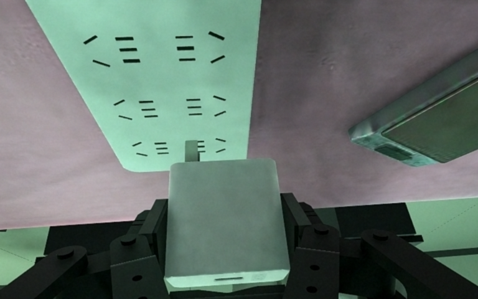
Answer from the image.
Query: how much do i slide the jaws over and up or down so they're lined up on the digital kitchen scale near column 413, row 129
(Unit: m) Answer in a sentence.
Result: To face the digital kitchen scale head-on, the hand should translate 0.141 m to the right and 0.026 m up.
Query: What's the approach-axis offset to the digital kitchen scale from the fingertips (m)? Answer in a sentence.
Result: The fingertips would come level with the digital kitchen scale after a forward move of 0.090 m.
